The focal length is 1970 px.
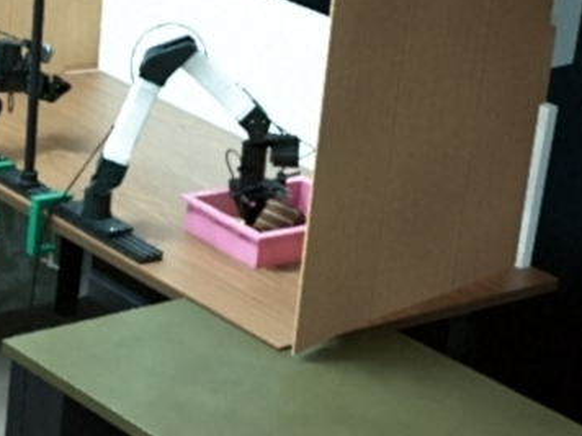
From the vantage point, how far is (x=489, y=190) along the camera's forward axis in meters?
4.276

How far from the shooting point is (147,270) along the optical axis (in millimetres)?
4161

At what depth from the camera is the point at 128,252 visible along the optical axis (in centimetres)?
421.0

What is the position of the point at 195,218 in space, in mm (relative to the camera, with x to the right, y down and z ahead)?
(-213, 0, 4383)

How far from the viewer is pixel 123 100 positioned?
529.0cm

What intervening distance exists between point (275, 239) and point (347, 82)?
0.623m

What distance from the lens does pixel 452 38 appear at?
13.078ft

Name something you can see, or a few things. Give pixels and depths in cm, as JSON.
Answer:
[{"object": "tub", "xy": [242, 244], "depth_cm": 426.5}]

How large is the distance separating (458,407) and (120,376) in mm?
642

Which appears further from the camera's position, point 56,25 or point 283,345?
point 56,25

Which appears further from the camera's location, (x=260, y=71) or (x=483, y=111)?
(x=260, y=71)

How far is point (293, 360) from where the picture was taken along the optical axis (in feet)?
12.605

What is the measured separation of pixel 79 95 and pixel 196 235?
1.033 meters

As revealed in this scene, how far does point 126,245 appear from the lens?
13.835 ft

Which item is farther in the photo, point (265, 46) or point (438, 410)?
point (265, 46)

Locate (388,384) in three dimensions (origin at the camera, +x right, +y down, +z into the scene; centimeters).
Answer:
(18.7, 32.1, 379.0)

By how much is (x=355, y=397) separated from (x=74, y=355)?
21.24 inches

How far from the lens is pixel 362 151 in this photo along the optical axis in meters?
3.841
